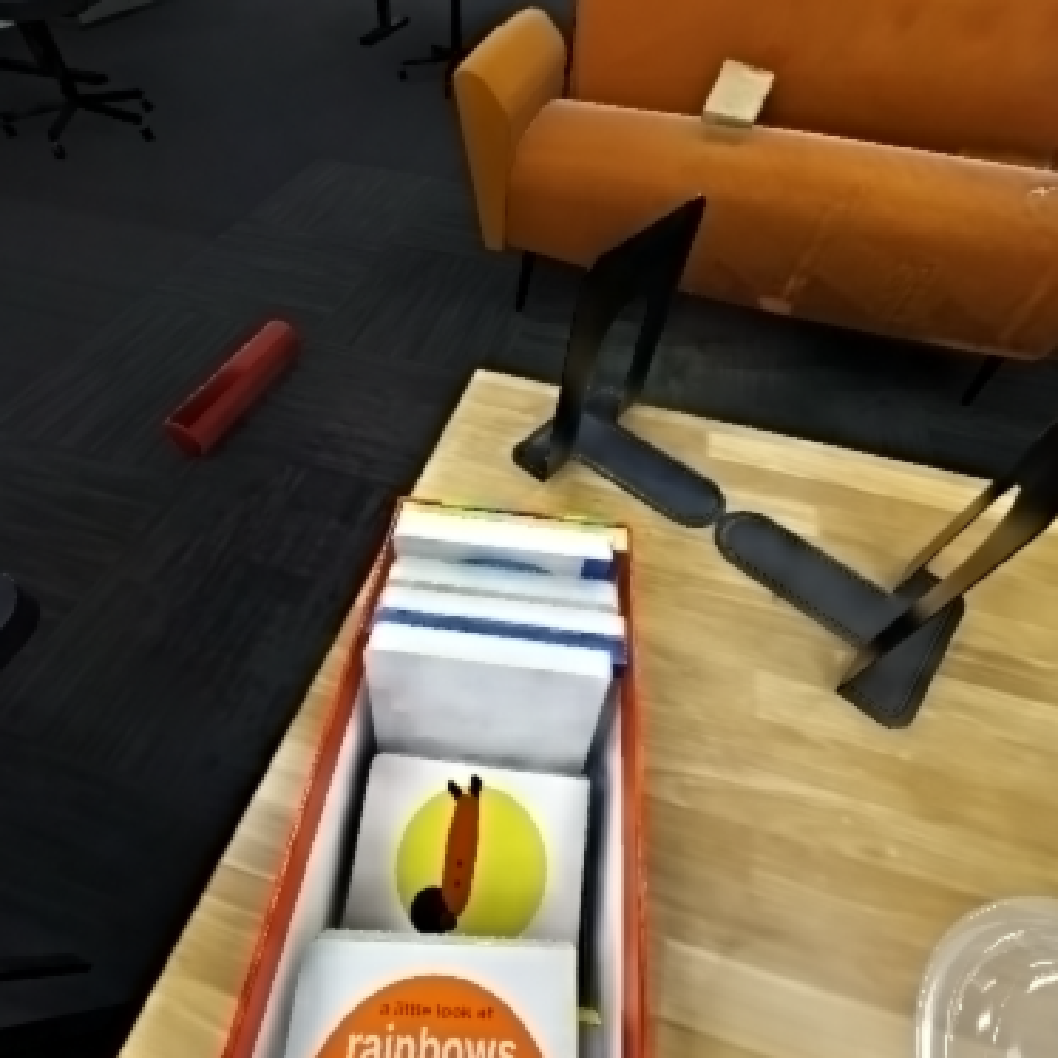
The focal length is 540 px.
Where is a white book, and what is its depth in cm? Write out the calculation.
Pixel: (449, 699)
Edges: (369, 685), (599, 714)
Size in pixels = √((599 - 369)² + (714 - 685)²) = 232 px
Physical size ≈ 8.8 cm
Distance from the camera = focal length · physical size / size in pixels = 540 · 8.8 / 232 = 20.5 cm
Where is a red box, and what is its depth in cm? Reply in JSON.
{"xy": [319, 866], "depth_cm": 18.7}
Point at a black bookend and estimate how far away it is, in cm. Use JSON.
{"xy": [906, 673], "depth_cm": 30.2}
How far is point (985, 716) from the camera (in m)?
0.29
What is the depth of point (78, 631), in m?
1.08
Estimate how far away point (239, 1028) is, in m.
0.14
